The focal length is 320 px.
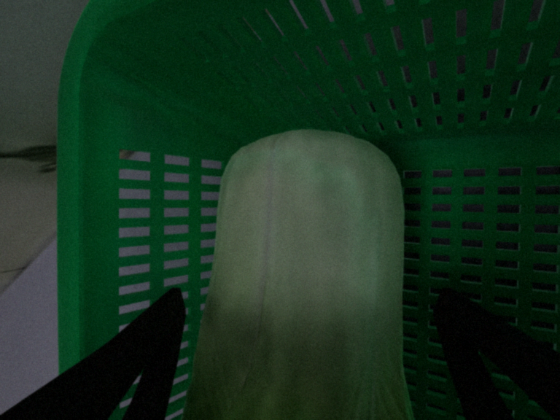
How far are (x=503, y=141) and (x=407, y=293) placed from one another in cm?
7.3

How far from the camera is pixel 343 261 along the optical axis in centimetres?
9.1

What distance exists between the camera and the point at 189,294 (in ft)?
0.437

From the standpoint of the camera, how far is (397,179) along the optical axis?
100 millimetres

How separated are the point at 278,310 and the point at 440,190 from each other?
0.306ft

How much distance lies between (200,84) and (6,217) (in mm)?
264

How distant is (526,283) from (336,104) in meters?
0.099

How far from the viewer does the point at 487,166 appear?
0.125 metres

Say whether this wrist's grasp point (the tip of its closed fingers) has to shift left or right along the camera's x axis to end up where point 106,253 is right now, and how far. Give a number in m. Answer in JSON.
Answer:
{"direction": "left", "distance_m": 0.070}

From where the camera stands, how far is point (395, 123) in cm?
12.8

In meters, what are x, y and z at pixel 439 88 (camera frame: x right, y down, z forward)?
(0.051, -0.039, 0.102)

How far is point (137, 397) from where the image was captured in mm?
93

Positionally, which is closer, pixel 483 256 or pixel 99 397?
pixel 99 397

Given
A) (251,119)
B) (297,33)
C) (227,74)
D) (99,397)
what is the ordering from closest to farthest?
(99,397), (297,33), (227,74), (251,119)

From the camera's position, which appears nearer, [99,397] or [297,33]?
[99,397]

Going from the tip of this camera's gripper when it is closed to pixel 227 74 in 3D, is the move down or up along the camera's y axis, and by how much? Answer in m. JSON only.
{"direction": "up", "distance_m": 0.079}

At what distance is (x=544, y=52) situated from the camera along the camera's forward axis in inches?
3.21

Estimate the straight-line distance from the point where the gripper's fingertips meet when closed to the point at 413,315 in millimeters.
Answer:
57

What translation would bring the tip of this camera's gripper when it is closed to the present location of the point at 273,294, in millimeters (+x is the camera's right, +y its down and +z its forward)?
(-13, -8, -22)

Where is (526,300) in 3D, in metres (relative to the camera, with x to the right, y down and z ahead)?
(0.094, 0.034, 0.120)

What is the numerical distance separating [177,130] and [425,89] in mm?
91

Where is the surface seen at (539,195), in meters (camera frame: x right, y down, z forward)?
(0.096, -0.005, 0.117)

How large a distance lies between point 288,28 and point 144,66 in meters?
0.053

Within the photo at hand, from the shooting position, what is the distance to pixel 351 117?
0.128 m

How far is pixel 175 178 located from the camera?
0.728 feet

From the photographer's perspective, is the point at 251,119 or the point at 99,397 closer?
the point at 99,397

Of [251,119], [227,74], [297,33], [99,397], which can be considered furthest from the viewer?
[251,119]
